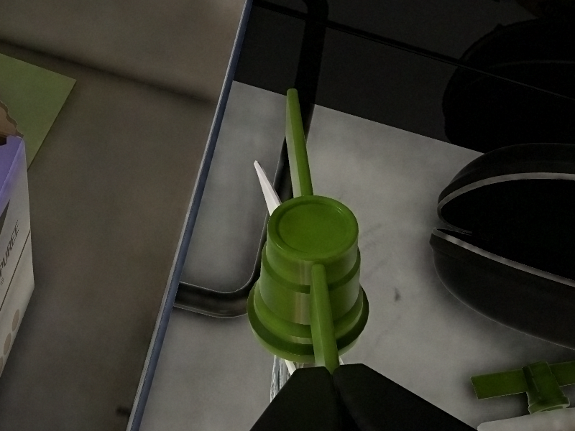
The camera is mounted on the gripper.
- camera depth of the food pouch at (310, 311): 123 mm
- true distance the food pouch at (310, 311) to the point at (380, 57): 272 mm
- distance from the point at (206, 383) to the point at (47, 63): 165 mm
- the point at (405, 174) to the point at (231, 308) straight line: 126 mm
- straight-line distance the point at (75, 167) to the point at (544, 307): 212 mm
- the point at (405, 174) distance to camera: 453 mm
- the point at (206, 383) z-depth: 376 mm
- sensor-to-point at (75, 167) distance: 390 mm
